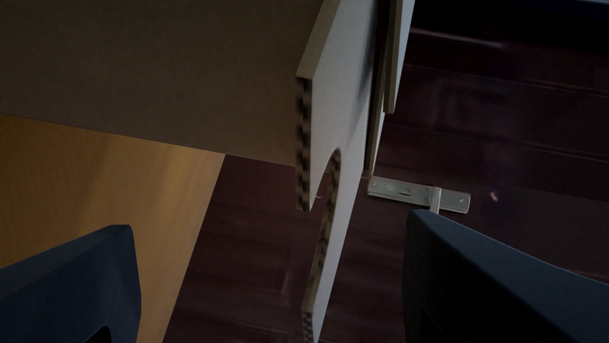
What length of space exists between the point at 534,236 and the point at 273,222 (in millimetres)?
681

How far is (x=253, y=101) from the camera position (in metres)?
0.186

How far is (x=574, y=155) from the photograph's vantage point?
1937 mm

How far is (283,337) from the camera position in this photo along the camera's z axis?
1669 millimetres

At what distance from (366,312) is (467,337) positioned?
5.523 ft

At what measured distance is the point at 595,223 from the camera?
182.1 cm

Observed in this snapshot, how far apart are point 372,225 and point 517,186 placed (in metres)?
0.416

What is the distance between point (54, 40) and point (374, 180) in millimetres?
1717

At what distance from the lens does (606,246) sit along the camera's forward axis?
1.786 metres

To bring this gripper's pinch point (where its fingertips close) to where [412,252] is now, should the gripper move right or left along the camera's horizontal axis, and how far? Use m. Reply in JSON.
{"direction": "right", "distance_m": 0.018}

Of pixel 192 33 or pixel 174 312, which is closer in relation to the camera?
pixel 192 33

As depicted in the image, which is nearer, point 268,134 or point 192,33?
point 192,33

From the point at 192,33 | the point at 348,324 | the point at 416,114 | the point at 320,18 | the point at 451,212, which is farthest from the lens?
the point at 416,114

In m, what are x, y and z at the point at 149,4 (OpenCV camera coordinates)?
(-0.037, -0.039, 0.164)

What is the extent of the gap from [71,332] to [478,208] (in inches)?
72.60

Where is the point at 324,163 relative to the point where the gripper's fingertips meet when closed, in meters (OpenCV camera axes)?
(0.008, -0.014, 0.023)

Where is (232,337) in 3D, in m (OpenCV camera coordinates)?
(-0.174, 0.401, 1.670)

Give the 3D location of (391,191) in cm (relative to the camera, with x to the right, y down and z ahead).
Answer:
(23.5, 5.4, 186.1)

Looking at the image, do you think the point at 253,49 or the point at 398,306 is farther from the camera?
the point at 398,306

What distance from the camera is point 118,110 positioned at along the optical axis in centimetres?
20.5

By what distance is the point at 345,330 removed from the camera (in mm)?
1676

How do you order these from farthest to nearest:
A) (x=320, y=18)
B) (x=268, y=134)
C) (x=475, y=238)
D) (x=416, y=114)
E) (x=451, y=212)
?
(x=416, y=114) > (x=451, y=212) > (x=268, y=134) > (x=320, y=18) > (x=475, y=238)

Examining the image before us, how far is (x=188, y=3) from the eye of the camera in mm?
161

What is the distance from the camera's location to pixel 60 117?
21.6cm

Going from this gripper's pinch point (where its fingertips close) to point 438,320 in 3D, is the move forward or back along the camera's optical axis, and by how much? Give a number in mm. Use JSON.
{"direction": "back", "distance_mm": 24}

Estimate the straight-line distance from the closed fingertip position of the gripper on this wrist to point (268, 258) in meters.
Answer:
1.696
